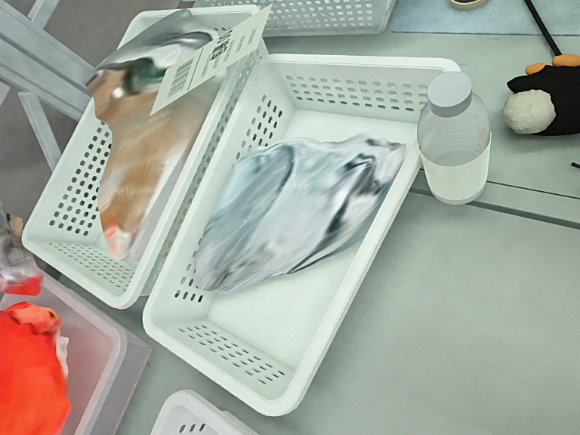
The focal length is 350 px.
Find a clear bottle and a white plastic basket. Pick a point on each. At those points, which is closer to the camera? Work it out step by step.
Clear bottle: pixel (454, 143), depth ≈ 29.7 cm
White plastic basket: pixel (334, 188), depth ≈ 43.0 cm
Depths: 29.7 < 43.0
Closer: clear bottle
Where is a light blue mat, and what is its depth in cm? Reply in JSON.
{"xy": [421, 17], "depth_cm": 52.4}
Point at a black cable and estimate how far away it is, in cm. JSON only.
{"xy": [556, 51], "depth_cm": 41.9}
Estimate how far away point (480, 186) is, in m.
0.386
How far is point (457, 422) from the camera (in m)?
0.358
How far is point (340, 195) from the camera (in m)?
0.423
